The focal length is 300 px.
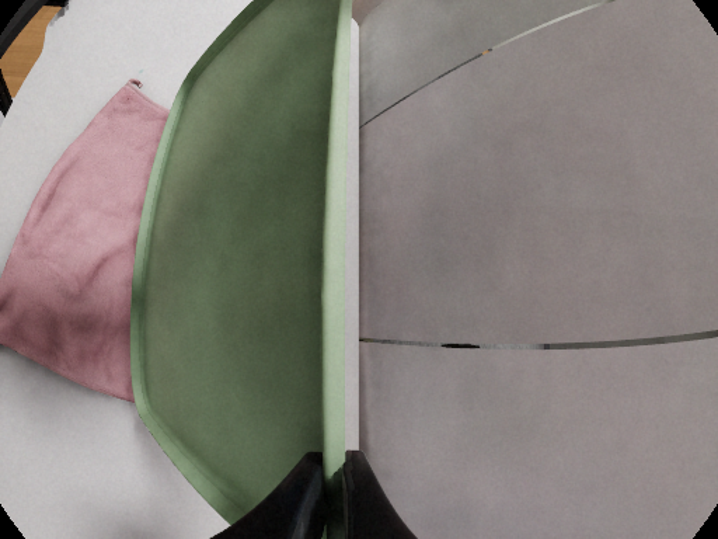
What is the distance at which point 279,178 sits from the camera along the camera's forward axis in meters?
0.110

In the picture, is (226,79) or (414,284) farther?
(414,284)

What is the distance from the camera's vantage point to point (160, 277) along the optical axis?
197 mm

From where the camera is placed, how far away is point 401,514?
381mm

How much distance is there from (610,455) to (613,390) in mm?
72

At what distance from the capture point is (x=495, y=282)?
0.307 metres

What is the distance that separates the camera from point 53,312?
0.189m

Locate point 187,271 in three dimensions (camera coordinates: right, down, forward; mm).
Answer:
(-104, 1, 158)

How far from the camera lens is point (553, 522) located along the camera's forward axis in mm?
199

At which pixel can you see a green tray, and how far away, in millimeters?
(272, 309), 101 millimeters

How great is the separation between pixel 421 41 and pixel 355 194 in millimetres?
324

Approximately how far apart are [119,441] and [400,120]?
616 mm

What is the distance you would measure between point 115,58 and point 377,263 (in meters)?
0.529

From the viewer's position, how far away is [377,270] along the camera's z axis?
1.521 ft

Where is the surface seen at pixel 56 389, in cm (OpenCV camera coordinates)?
(-33.6, 13.3, 18.4)

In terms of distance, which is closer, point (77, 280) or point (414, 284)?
point (77, 280)

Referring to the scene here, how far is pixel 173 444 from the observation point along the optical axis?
152mm

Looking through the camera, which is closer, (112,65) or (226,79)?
(226,79)
